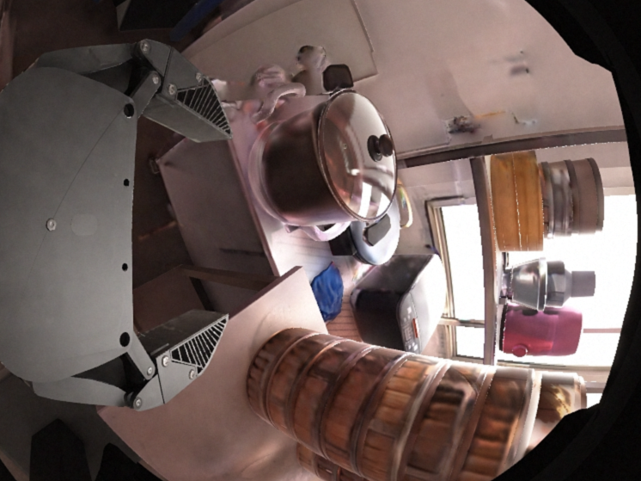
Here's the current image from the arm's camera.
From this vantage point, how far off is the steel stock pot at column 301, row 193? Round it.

about 53 cm

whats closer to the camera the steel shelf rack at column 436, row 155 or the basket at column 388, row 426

the basket

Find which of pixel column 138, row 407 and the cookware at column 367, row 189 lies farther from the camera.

the cookware at column 367, row 189

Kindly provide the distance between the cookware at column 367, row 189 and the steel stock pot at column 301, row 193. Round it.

about 13 cm

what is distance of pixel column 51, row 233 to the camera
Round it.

about 4 cm

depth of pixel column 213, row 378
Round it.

about 42 cm

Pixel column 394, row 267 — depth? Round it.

about 94 cm

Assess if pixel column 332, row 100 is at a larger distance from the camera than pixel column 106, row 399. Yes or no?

yes

